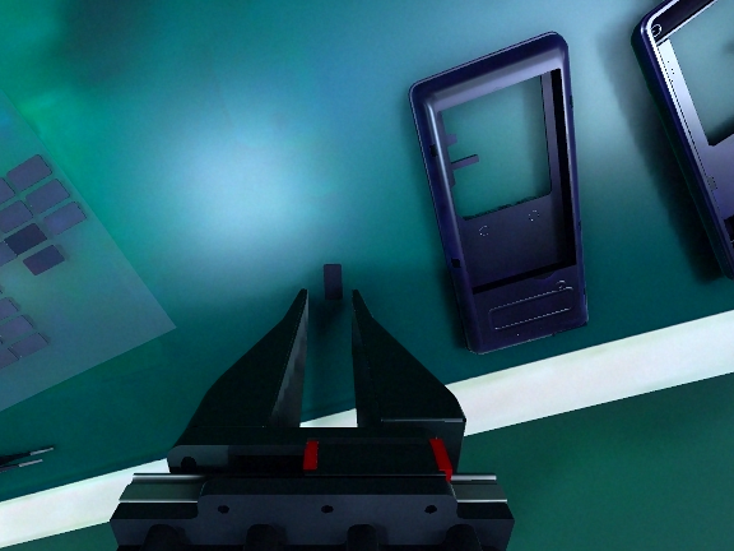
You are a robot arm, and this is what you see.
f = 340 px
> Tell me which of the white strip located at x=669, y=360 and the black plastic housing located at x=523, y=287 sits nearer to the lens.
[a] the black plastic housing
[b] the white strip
a
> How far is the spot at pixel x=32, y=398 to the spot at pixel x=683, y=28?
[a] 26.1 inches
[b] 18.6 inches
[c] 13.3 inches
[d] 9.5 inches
c
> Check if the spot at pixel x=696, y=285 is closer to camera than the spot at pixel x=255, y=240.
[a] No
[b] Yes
a
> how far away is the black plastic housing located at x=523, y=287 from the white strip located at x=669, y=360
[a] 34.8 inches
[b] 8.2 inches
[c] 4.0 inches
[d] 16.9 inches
c
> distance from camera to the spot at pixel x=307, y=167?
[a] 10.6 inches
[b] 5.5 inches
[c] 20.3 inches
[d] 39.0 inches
b
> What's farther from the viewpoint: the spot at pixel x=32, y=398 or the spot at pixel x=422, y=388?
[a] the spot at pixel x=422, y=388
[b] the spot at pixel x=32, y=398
b
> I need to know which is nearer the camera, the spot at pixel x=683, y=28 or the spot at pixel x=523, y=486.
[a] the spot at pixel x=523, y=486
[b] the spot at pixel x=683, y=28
b
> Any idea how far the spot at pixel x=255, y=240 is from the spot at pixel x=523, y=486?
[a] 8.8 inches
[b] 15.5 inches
a
